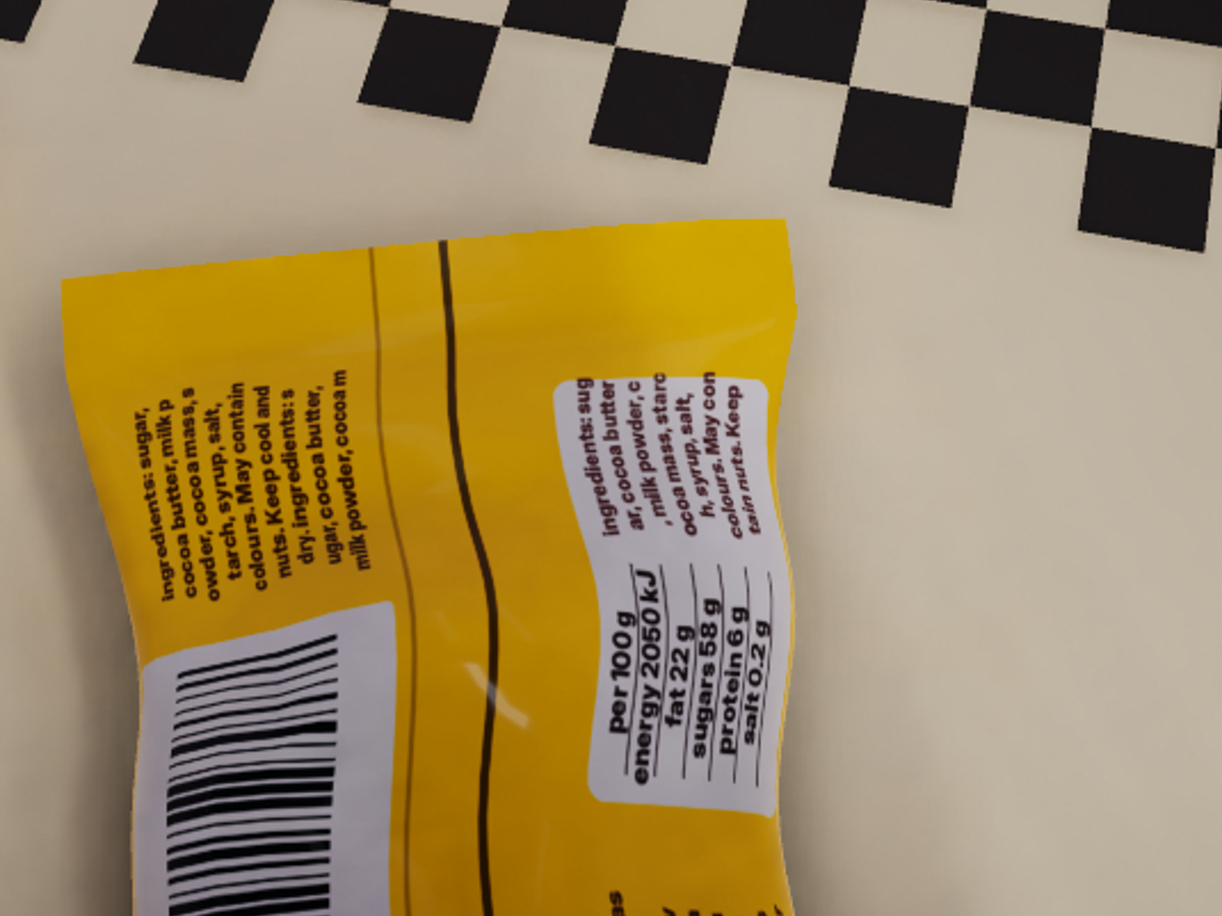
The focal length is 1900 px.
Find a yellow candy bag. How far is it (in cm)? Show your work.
Position in the image: (325, 464)
Edges: (132, 845), (778, 816)
Size in the image = √((778 − 132)² + (845 − 816)²) = 647 px
Actual size ≈ 5.0 cm
Depth = focal length × actual size ÷ size in the image = 1900 × 5.0 ÷ 647 = 14.7 cm
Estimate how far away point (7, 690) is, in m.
0.171
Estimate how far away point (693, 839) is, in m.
0.143
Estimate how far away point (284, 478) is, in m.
0.159
